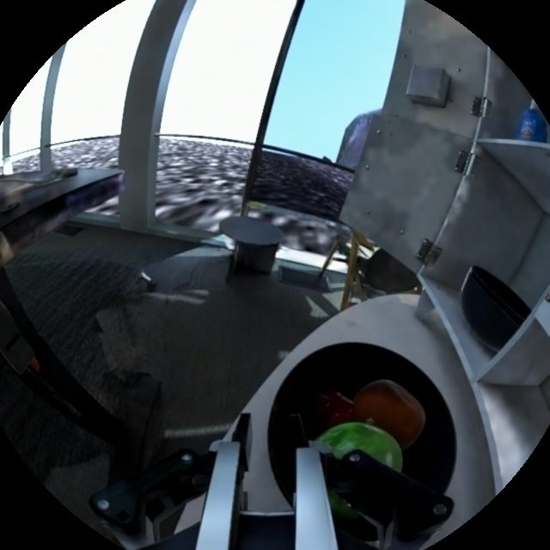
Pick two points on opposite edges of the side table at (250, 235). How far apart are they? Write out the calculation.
True span ≈ 39.4 cm
Edge pixels: (247, 268), (252, 217)
Span in pixels = √((252 − 247)² + (268 − 217)²) = 51 px
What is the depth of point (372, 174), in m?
0.42
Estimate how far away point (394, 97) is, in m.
0.33
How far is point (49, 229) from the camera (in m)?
0.10
